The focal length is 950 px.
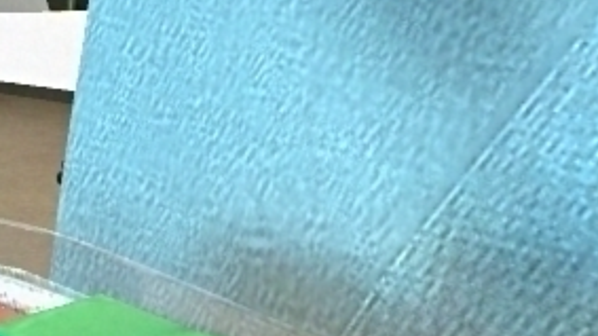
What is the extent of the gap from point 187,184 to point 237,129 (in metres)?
0.039

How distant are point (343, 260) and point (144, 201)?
0.119 meters

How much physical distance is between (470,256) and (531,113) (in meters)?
0.057

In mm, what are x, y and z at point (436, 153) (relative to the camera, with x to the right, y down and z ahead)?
(52, -6, 370)

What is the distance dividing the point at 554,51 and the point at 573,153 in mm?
38

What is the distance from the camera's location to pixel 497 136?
35.8 centimetres

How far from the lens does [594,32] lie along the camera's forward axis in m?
0.345

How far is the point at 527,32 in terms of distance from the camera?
35.8 cm

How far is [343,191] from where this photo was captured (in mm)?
391

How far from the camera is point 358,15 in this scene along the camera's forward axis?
15.68 inches

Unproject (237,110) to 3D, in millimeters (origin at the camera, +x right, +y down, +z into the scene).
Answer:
(-28, -26, 429)

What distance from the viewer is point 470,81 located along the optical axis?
0.367 m

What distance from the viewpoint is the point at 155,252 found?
1.484 feet

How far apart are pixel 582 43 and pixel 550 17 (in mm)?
16

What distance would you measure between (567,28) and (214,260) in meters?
0.181

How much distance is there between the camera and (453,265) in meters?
0.360

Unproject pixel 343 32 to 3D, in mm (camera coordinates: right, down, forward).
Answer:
(18, -57, 401)

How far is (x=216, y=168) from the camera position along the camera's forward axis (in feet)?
1.422
